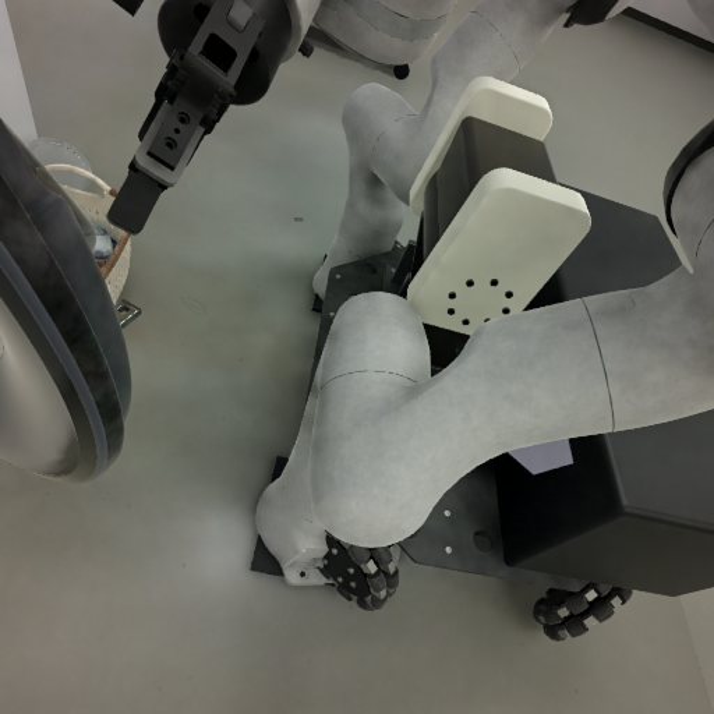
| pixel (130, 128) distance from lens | 114 cm |
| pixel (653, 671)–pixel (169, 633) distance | 72 cm |
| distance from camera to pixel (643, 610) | 78 cm |
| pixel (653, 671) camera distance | 73 cm |
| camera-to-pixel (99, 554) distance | 61 cm |
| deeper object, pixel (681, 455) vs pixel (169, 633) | pixel (169, 633) |
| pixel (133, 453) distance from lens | 69 cm |
